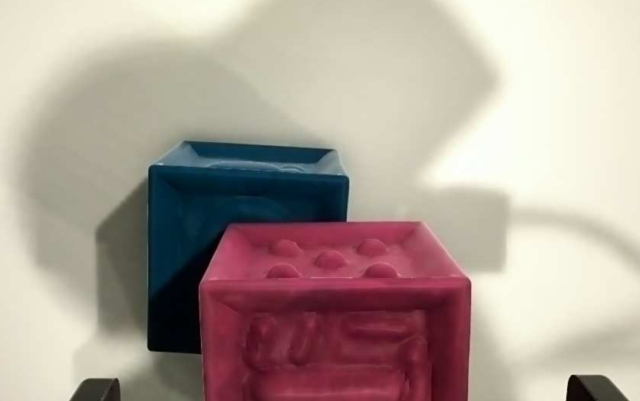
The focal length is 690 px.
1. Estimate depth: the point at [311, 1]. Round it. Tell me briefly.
23 cm.
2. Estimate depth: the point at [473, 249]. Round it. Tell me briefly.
Estimated at 25 cm.
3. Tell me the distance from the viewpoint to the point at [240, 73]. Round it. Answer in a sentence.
It's about 23 cm away.
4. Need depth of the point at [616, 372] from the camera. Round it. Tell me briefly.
Roughly 26 cm from the viewpoint.
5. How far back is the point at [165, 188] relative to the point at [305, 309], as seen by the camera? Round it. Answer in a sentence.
The point at [165, 188] sits 5 cm further back.
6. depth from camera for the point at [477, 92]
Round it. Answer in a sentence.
The depth is 23 cm.
